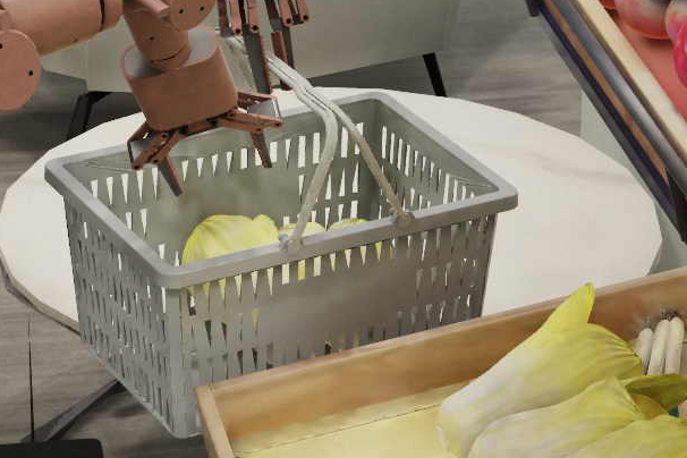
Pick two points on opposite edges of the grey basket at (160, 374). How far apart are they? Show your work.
Real span ≈ 40.7 cm
Edges: (77, 306), (458, 146)
Apparent span = √((458 − 77)² + (306 − 146)²) = 413 px
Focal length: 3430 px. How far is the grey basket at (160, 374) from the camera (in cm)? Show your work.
Distance = focal length × real span ÷ apparent span = 3430 × 40.7 ÷ 413 = 338.0 cm
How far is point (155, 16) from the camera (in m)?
2.99
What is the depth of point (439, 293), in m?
3.31
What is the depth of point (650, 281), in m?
3.17
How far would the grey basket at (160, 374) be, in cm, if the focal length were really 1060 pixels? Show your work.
Distance = focal length × real span ÷ apparent span = 1060 × 40.7 ÷ 413 = 104.5 cm
